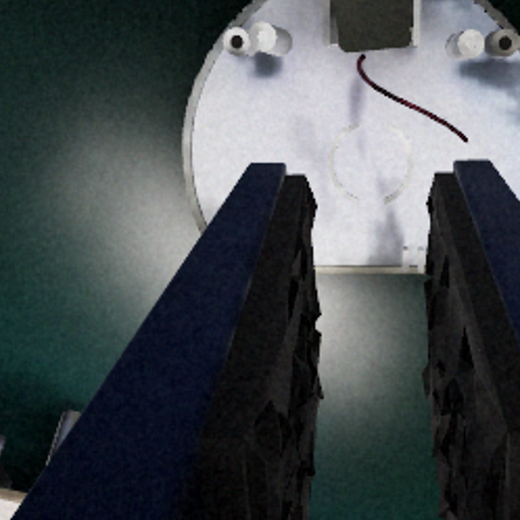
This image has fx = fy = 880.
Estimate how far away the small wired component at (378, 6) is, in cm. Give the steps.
True size ≈ 1.5 cm
Opposite edges: (334, 10), (408, 5)
Size in the image = √((408 - 334)² + (10 - 5)²) = 74 px
Depth = focal length · true size / size in the image = 880 · 1.5 / 74 = 17.8 cm
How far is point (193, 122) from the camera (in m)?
0.195
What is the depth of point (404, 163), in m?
0.199
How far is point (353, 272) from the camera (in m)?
0.205
